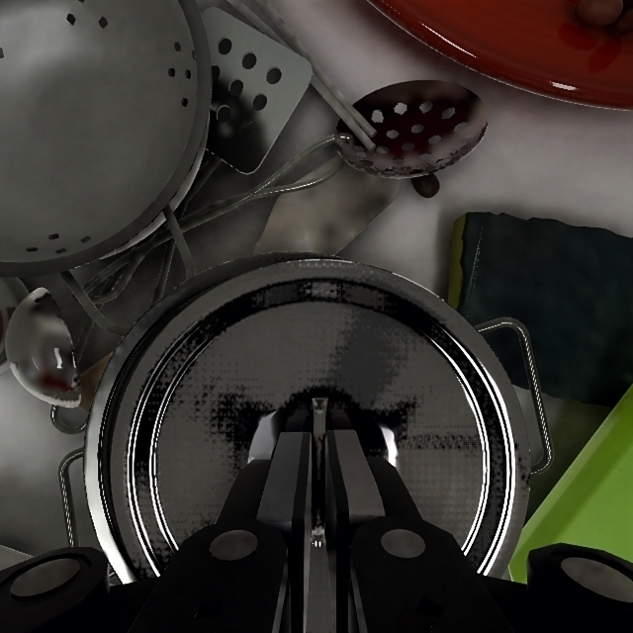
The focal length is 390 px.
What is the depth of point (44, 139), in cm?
12.5
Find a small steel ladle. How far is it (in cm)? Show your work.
Position in the image: (36, 367)
Edges: (24, 298), (56, 405)
Span in the image = √((56 − 24)² + (405 − 298)²) = 112 px
True span ≈ 3.2 cm
Depth = focal length × true span / span in the image = 390 × 3.2 / 112 = 11.1 cm
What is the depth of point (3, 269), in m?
0.094
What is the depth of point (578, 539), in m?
0.107
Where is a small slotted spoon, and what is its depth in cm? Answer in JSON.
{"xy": [443, 150], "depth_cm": 11.9}
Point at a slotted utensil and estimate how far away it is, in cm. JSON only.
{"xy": [248, 142], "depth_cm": 12.5}
